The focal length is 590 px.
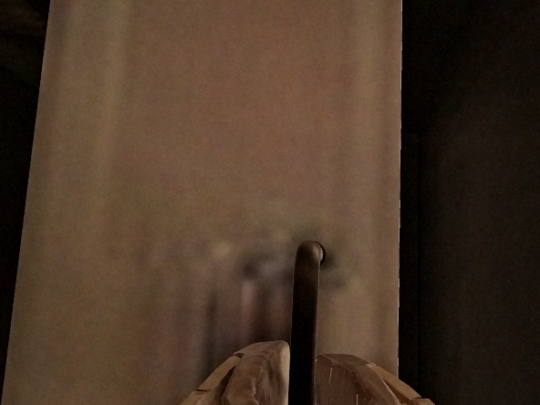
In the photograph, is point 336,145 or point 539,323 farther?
point 539,323

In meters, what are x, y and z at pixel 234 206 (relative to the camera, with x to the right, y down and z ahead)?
(-0.013, 0.001, 0.221)

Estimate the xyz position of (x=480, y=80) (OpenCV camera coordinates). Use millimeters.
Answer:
(166, -96, 460)

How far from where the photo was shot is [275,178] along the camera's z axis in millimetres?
220

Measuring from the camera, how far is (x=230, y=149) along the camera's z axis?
22.5 cm

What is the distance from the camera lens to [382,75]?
0.222 m

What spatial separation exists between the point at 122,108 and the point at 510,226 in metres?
0.251

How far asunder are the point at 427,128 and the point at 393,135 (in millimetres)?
592

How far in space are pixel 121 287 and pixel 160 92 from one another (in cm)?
7.6

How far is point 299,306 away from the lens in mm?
182

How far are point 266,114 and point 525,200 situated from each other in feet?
0.608

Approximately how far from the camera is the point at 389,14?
0.740 feet

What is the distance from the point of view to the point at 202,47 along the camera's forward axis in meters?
0.233

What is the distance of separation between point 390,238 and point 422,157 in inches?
25.29

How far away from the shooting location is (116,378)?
0.216m

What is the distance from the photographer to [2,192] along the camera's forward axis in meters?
0.595

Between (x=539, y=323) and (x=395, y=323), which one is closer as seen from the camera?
(x=395, y=323)

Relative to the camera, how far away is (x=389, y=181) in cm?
21.5

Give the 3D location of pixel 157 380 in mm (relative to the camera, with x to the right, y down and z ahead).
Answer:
(-40, 64, 214)

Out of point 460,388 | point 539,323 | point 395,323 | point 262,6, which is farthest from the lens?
point 460,388

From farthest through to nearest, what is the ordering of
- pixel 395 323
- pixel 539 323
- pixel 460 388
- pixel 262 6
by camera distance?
pixel 460 388, pixel 539 323, pixel 262 6, pixel 395 323

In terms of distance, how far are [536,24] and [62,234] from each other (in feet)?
0.876

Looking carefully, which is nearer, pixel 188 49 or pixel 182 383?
pixel 182 383
